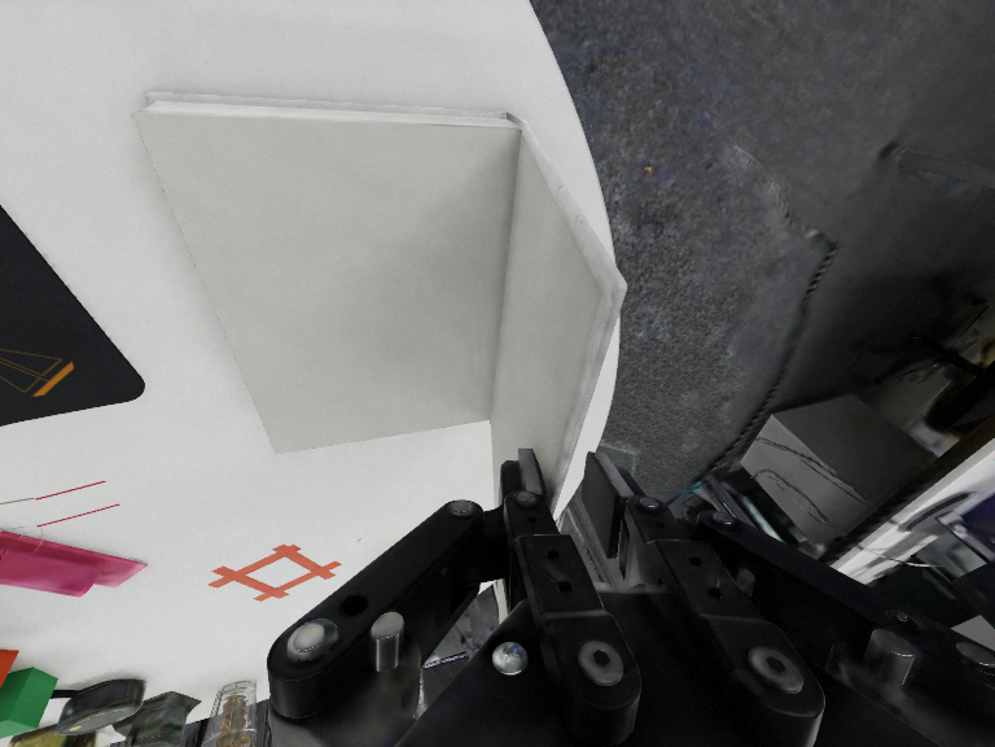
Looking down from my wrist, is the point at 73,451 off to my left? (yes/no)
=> yes
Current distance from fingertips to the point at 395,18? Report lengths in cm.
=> about 23.4 cm
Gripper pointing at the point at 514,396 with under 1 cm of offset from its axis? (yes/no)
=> no
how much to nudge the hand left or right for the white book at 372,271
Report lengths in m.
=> left by 0.098 m
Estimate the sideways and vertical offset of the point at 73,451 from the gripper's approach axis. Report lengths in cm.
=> left by 34.3 cm / down by 5.1 cm
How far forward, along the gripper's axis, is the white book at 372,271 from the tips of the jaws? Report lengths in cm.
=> about 10.6 cm
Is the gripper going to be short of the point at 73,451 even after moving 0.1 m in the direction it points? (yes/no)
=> yes
